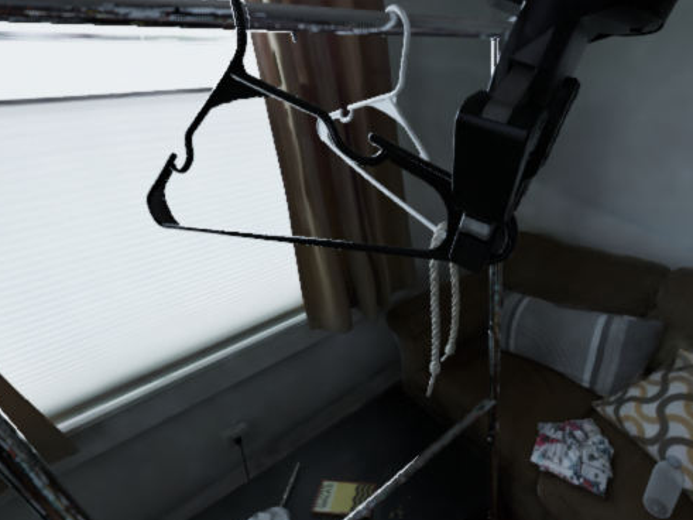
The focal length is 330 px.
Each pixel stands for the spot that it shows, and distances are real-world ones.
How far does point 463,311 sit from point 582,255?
0.596 meters

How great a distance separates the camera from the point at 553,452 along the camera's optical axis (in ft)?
3.095

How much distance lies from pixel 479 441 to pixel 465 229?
1.312 m

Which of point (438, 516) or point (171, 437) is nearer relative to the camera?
point (438, 516)

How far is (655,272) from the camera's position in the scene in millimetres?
1149

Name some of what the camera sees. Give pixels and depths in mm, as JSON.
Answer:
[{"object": "white coat hanger", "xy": [391, 108], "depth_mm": 456}, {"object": "black coat hanger", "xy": [251, 88], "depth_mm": 253}, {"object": "white rope", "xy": [435, 365], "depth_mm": 491}, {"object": "striped pillow", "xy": [579, 337], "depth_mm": 1189}, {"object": "white floral cloth", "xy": [562, 444], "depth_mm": 945}]

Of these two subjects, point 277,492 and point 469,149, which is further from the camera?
point 277,492

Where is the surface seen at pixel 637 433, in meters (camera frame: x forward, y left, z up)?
(0.893, -0.919, -0.545)

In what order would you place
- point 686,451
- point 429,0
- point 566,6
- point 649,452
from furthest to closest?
point 429,0
point 649,452
point 686,451
point 566,6

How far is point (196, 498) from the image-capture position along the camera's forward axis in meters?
1.479

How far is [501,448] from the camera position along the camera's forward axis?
42.12 inches

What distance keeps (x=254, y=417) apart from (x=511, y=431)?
1.126 metres

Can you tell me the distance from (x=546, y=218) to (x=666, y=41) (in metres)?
0.896

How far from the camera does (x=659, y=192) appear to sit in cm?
131.3

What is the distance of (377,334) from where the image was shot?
1.860 m

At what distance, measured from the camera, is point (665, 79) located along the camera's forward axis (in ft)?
3.934

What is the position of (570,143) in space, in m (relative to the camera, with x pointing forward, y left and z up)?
(1.575, -1.181, 0.606)

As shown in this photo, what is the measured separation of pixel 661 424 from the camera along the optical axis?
844mm
